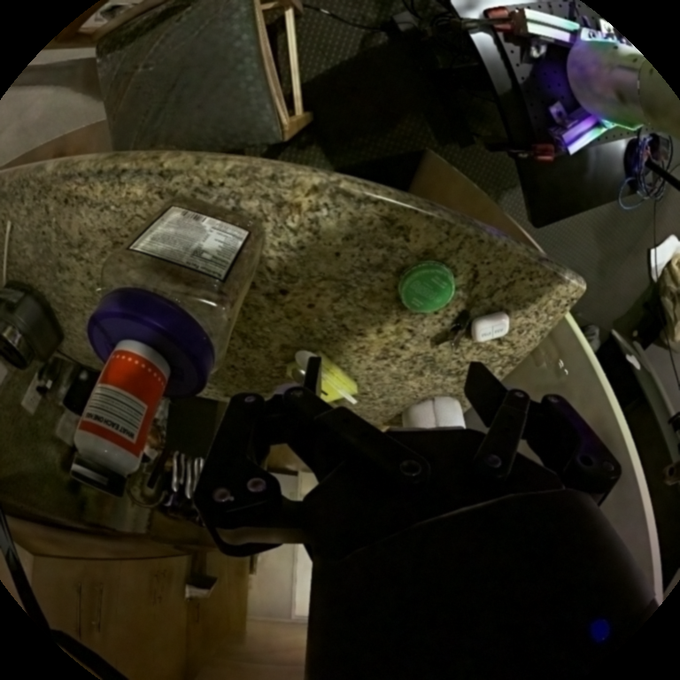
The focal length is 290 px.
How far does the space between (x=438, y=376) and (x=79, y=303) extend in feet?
2.223

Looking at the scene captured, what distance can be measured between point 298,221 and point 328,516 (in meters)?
0.285

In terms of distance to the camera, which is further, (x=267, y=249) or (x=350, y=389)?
(x=350, y=389)

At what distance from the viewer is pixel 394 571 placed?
0.108 ft

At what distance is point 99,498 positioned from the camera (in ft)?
2.629

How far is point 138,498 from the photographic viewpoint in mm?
1192

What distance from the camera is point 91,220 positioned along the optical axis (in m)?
0.256

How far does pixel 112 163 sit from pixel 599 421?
6.333 ft

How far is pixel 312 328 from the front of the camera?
411 mm

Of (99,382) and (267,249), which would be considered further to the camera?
(267,249)

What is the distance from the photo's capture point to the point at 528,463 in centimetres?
7.4

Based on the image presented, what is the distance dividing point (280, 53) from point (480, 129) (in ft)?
2.827

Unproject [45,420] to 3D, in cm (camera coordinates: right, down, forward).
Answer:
(-92.0, 25.0, 53.0)

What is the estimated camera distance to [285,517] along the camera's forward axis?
0.218 feet

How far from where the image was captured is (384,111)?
86.8 centimetres

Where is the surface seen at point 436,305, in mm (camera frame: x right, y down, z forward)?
(123, -44, 352)

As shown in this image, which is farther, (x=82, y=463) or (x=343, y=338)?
(x=343, y=338)
